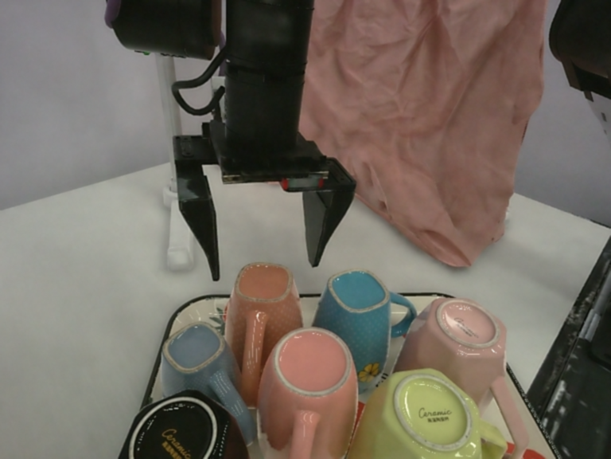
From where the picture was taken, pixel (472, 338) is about 10.5 in away.
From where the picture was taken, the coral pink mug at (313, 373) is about 9.6 in away.
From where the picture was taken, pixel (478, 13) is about 17.0 in away.
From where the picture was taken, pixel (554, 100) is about 25.9 in away.
